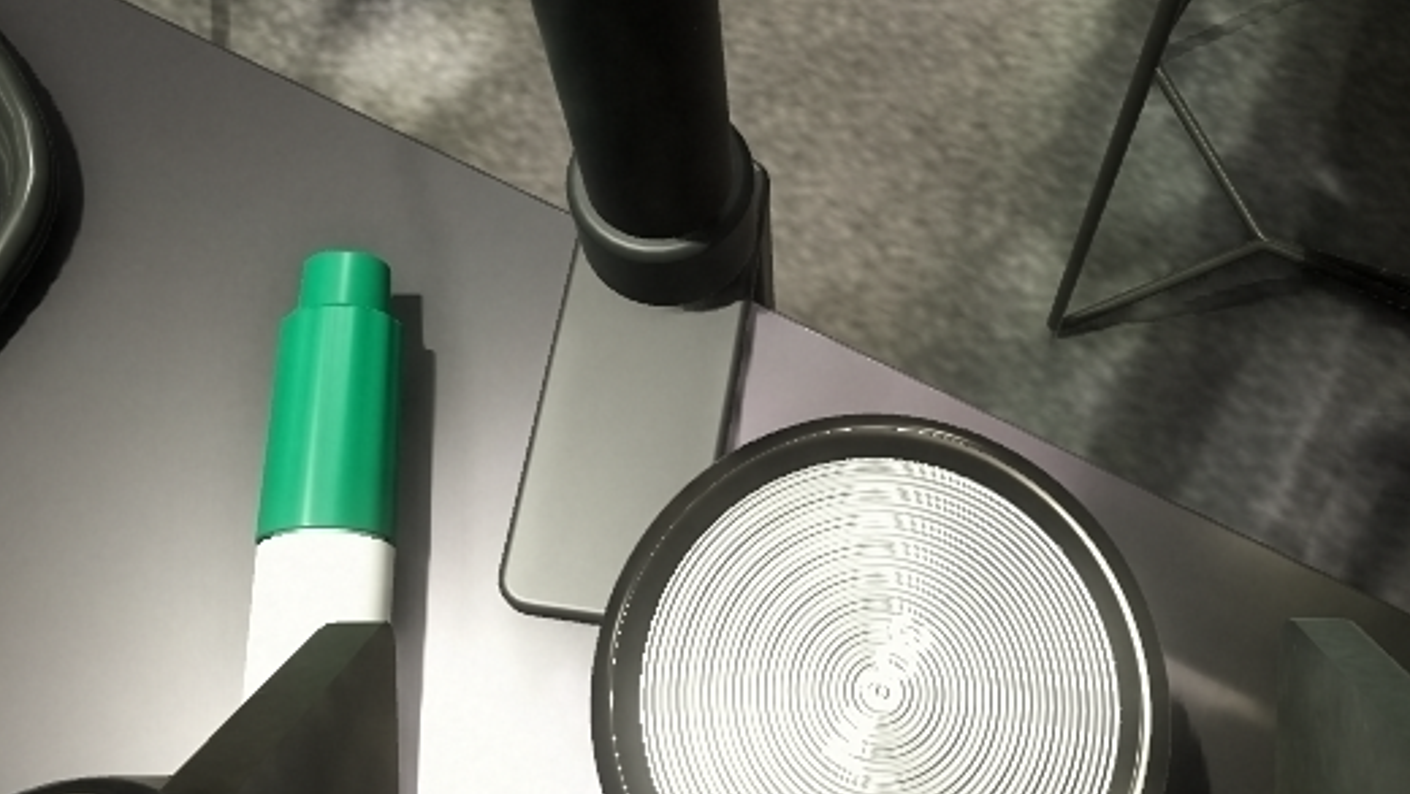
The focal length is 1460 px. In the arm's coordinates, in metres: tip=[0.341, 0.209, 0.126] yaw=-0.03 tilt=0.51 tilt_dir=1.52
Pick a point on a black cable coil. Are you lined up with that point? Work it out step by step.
Black cable coil: at (23, 239)
Going straight down, the gripper lands at: (826, 766)
Gap right in the image ≈ -0.123 m
Gap up in the image ≈ 0.077 m
Image right, in the arm's axes = (cos(yaw), sin(yaw)) = (cos(-0.03), sin(-0.03)) = (1.000, -0.030)
Image up, in the arm's axes = (-sin(yaw), cos(yaw)) = (0.030, 1.000)
Move = gap right × image right + gap up × image up = -0.123 × (1.000, -0.030) + 0.077 × (0.030, 1.000) = (-0.121, 0.081) m
Goal = tip + move = (0.341, 0.209) + (-0.121, 0.081) = (0.220, 0.290) m
Length of the move = √((-0.121)² + 0.081²) = 0.146 m
Lined up (within 0.02 m)? 0.146 ≥ 0.02, so no
